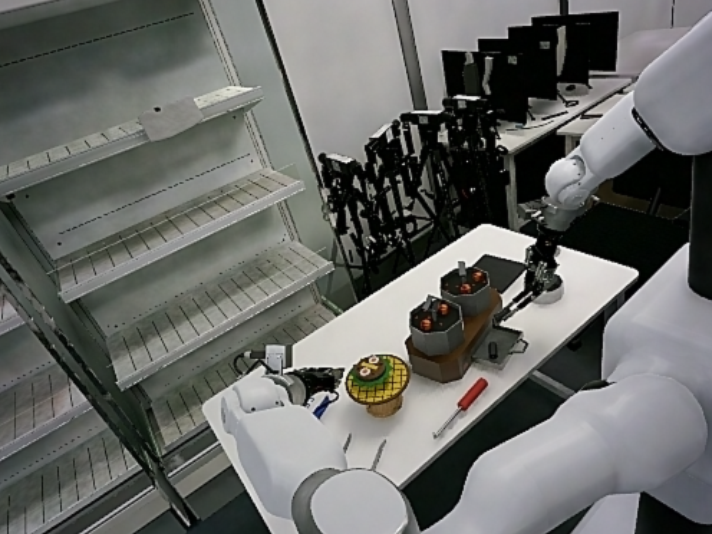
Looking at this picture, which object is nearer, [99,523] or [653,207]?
[99,523]

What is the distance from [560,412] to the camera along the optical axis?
1.675 ft

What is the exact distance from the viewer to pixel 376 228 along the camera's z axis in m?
2.054

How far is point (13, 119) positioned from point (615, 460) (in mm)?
1871

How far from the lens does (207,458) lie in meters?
1.716

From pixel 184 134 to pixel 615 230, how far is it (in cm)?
184.0

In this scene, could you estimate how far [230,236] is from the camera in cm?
203.4

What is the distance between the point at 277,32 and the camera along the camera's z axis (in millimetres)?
2187

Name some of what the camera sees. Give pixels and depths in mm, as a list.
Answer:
- grey octagonal container [448, 323]: 1146 mm
- round yellow disc [385, 391]: 1069 mm

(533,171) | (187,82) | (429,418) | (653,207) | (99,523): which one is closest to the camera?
(429,418)

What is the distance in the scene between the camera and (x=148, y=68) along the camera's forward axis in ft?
5.552

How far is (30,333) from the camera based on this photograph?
1733 millimetres

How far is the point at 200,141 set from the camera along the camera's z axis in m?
1.857

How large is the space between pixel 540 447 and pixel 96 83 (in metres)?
1.787

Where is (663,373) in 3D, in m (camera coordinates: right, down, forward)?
(0.353, 0.123, 0.518)

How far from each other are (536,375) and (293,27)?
6.336ft

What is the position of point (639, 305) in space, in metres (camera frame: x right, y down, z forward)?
(0.369, 0.050, 0.590)

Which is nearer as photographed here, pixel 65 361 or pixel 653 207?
pixel 65 361
